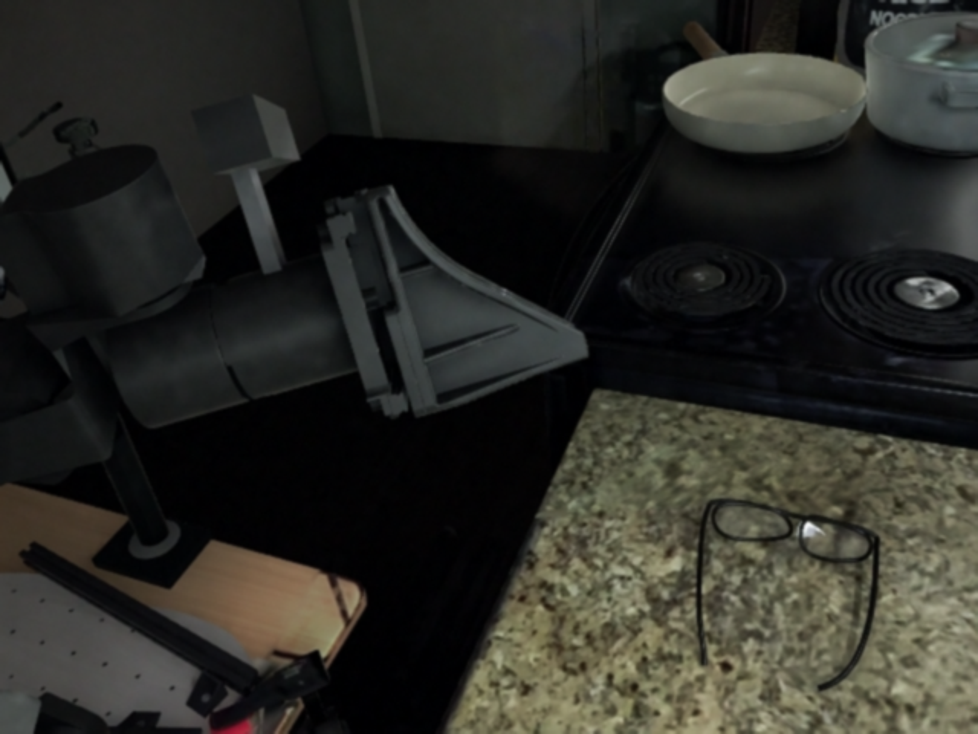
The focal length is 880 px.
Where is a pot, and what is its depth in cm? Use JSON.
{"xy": [926, 112], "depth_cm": 114.7}
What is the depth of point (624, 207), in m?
1.15
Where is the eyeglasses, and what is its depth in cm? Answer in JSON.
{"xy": [818, 542], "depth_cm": 74.2}
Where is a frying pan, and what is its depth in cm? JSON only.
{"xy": [757, 120], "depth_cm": 130.1}
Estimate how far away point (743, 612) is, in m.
0.71
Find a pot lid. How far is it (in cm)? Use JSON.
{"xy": [926, 34], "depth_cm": 120.9}
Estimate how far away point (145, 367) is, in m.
0.38
